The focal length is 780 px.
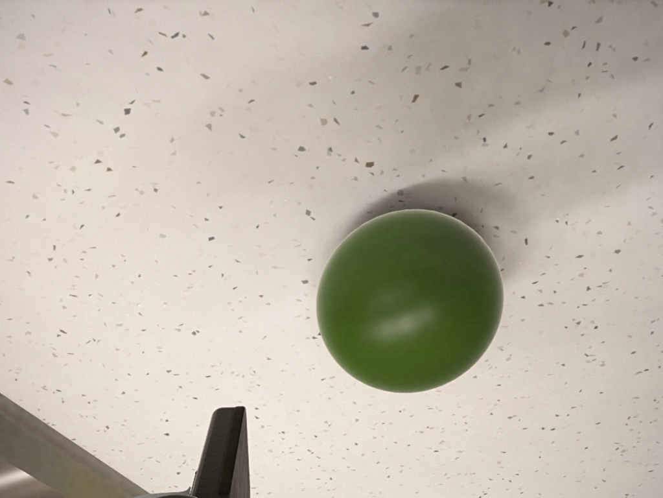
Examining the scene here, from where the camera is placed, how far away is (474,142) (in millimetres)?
250

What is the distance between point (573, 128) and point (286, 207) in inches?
3.82

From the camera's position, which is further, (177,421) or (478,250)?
(177,421)

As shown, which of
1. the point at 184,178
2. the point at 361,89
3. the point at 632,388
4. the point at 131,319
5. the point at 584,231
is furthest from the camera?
the point at 632,388

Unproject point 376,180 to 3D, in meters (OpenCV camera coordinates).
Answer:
(0.015, -0.023, 0.260)

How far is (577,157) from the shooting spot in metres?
0.256

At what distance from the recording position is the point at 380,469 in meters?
0.402

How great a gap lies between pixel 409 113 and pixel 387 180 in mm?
28

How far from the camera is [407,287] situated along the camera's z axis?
0.231 meters

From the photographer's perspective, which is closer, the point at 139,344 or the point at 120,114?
the point at 120,114

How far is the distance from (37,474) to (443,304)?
0.846ft

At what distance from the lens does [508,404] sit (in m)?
0.362

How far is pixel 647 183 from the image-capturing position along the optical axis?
0.265m

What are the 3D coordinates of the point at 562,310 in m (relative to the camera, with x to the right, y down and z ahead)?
(0.093, 0.025, 0.313)

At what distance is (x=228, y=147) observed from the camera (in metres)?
0.247

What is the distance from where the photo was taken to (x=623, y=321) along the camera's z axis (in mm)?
320

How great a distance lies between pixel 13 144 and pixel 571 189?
182 mm
